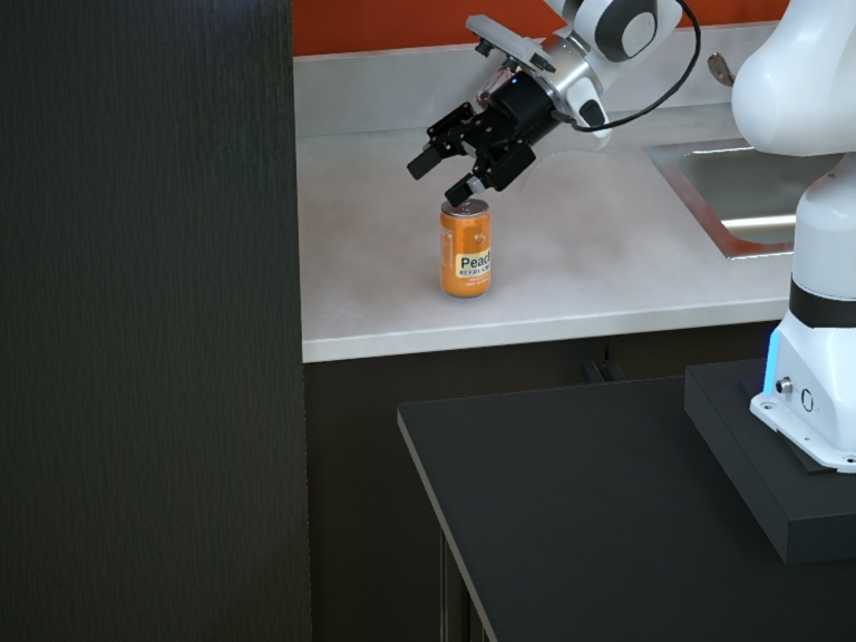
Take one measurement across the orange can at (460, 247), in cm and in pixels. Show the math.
True size ≈ 5.5 cm
Opposite edges: (440, 247), (490, 247)
Apparent size = 490 - 440 = 50 px
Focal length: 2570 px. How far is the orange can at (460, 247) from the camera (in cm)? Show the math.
Distance = focal length × true size / apparent size = 2570 × 5.5 / 50 = 282.7 cm
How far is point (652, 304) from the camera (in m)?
2.843
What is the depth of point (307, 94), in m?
3.293
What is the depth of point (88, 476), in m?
2.705
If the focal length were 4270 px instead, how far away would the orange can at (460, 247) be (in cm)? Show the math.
Distance = focal length × true size / apparent size = 4270 × 5.5 / 50 = 469.7 cm
